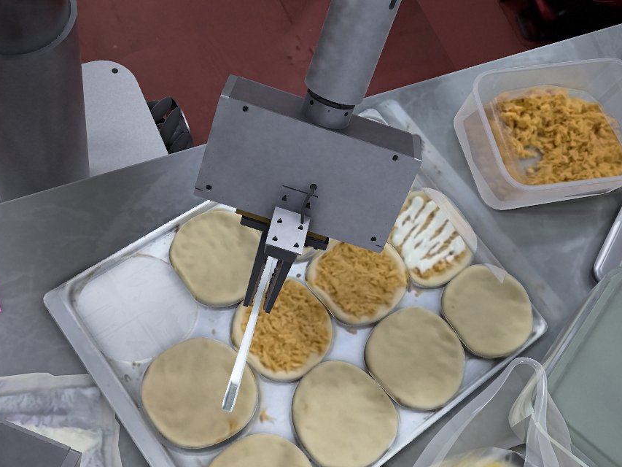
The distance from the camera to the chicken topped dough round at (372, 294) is 804 millimeters.
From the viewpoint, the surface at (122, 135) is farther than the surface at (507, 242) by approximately 631 millimeters.
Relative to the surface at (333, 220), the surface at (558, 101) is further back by 377 millimeters.
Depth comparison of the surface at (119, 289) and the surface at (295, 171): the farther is the surface at (119, 289).
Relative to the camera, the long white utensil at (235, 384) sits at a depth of 619 millimeters.
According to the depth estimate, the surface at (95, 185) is 794 millimeters from the camera.
